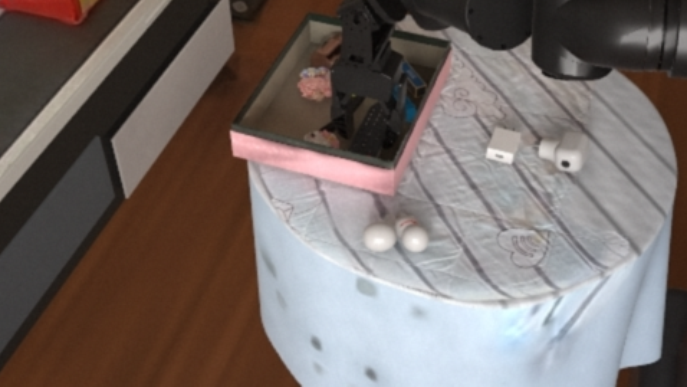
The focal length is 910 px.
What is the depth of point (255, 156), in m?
1.293
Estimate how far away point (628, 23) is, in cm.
77.2
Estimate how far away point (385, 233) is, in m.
1.145
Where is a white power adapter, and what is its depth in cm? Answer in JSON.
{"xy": [500, 144], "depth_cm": 127.2}
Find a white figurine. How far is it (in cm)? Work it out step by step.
Position in the image: (385, 238)
Edges: (362, 231), (428, 231)
Size in the image = 428 - 362 = 66 px
Real size ≈ 8.2 cm
Distance from the camera = focal length · real size / size in the image = 910 · 8.2 / 66 = 113.1 cm
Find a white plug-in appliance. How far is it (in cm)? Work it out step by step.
Position in the image: (575, 148)
Edges: (546, 138), (586, 158)
Size in the image = √((586 - 546)² + (158 - 138)²) = 45 px
Real size ≈ 6.0 cm
Distance from the camera = focal length · real size / size in the image = 910 · 6.0 / 45 = 121.3 cm
